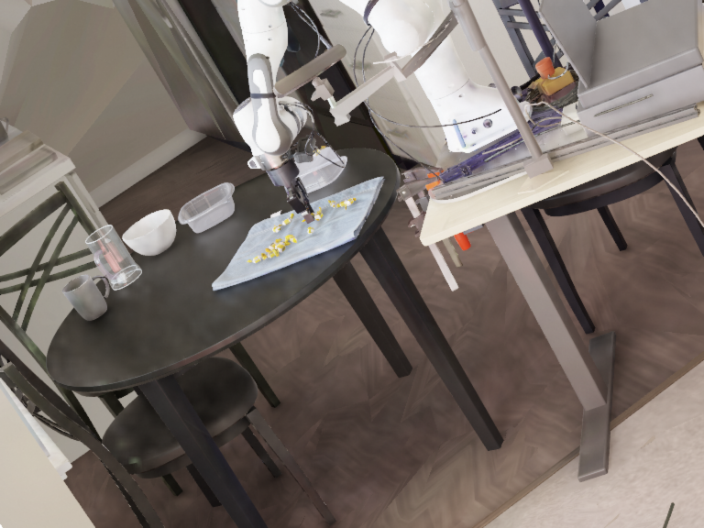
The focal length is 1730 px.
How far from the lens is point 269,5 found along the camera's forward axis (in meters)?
4.08

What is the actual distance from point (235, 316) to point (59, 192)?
1563 millimetres

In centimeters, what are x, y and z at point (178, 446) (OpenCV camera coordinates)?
(-45.0, 47.3, 448.4)

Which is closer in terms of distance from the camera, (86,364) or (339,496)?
(86,364)

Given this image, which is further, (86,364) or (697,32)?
(86,364)

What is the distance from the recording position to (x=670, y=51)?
3837mm

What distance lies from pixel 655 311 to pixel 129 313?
4.747ft

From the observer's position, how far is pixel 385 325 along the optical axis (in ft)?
16.96

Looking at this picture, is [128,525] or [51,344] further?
[128,525]

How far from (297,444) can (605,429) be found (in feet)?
3.79

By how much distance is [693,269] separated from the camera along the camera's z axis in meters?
4.90

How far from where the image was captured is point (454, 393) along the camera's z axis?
4.53 m

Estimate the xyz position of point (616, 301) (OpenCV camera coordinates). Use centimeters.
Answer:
(75.8, 10.6, 496.7)

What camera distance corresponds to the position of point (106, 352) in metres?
4.45

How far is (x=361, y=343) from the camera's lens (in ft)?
18.31

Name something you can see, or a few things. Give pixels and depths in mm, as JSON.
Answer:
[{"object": "clear glass mug", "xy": [104, 248], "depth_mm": 4781}, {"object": "gray box", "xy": [630, 52], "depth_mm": 3948}, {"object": "chair", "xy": [31, 217], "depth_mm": 5577}, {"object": "gray mug", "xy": [82, 284], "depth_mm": 4662}, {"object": "empty clear plastic container", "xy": [214, 201], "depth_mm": 4996}]

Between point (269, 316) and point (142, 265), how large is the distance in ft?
2.93

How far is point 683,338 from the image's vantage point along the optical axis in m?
4.60
